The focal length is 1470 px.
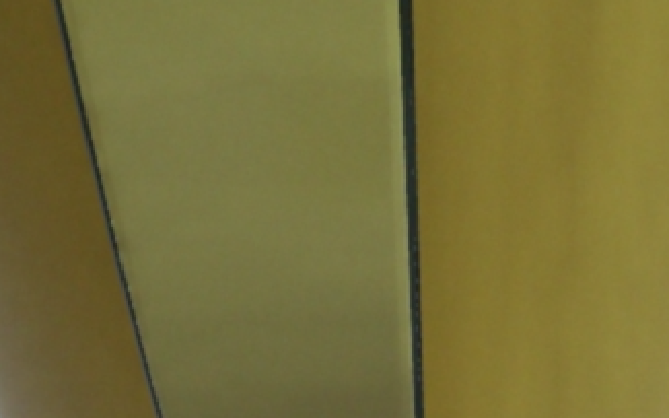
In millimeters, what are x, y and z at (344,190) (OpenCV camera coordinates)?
(1, -1, 91)

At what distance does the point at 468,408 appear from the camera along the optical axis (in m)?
0.184

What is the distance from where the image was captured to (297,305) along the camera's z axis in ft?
0.325

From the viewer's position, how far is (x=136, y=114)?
8.8 centimetres

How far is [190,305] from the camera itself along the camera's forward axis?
0.099 metres

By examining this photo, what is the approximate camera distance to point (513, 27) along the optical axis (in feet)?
0.472

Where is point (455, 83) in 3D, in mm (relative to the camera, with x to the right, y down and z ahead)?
(12, -13, 147)

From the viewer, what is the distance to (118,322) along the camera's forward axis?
18.1 cm

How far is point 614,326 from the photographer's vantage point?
0.182 m

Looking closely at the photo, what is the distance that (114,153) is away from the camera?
0.090 meters

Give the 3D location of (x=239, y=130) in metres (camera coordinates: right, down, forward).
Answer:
(-0.006, -0.005, 0.088)

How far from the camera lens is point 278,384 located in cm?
10.6

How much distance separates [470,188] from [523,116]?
0.011 meters
